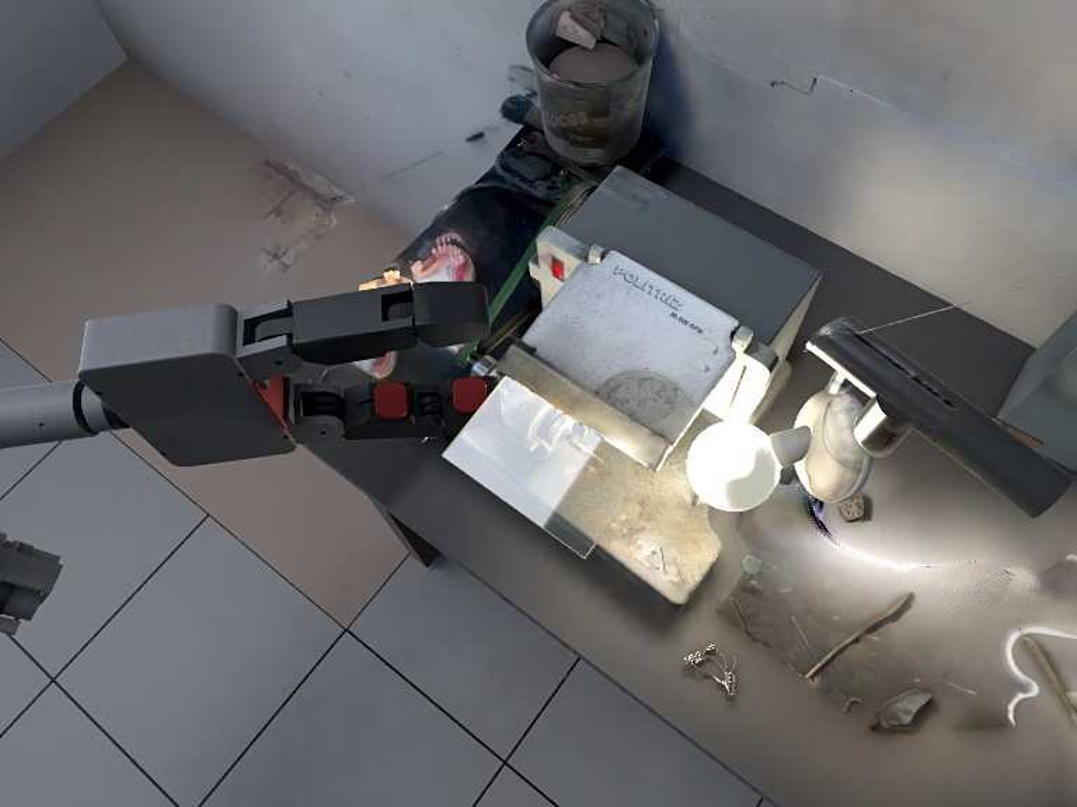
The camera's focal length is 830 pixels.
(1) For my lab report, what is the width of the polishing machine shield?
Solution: 0.166 meters
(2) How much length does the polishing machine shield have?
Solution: 0.241 meters
